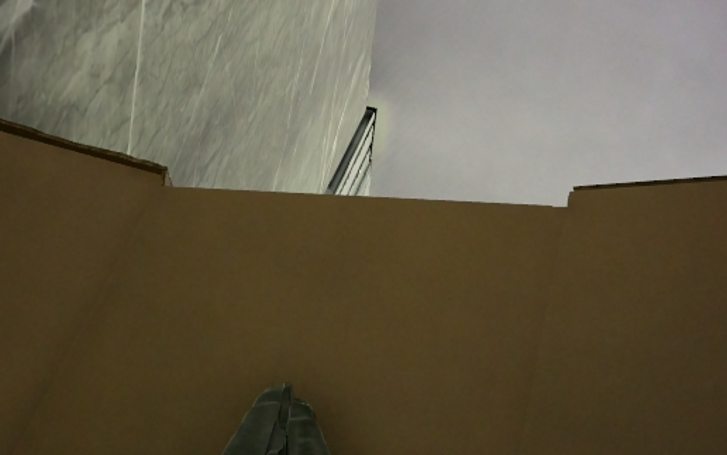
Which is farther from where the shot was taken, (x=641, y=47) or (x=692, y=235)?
(x=641, y=47)

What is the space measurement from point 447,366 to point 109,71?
0.635ft

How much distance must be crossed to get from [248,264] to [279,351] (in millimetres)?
25

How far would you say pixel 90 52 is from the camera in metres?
0.28

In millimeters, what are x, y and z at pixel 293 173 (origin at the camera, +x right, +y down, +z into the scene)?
(-51, -39, 599)

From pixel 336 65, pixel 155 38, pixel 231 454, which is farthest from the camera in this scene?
pixel 336 65

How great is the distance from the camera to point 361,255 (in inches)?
6.91

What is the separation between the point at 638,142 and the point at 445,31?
0.737 feet

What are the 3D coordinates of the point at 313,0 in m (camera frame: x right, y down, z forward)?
(-0.032, -0.147, 0.534)

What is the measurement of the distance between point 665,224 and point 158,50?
232 millimetres

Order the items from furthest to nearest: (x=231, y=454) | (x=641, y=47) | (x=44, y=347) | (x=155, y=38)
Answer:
(x=641, y=47) → (x=155, y=38) → (x=44, y=347) → (x=231, y=454)

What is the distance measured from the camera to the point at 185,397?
165mm

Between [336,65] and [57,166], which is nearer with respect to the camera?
[57,166]

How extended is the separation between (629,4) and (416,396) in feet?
2.26

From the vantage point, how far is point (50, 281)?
0.19 meters

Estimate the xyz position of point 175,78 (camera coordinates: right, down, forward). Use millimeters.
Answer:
(-80, -64, 352)

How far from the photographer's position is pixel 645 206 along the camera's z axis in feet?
0.52

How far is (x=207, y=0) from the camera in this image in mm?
365

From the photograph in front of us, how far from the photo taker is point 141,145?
0.34 meters

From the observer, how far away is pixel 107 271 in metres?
0.19

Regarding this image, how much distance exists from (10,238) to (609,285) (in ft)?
0.45

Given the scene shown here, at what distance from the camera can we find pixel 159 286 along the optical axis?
0.19 metres

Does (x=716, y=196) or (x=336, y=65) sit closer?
(x=716, y=196)
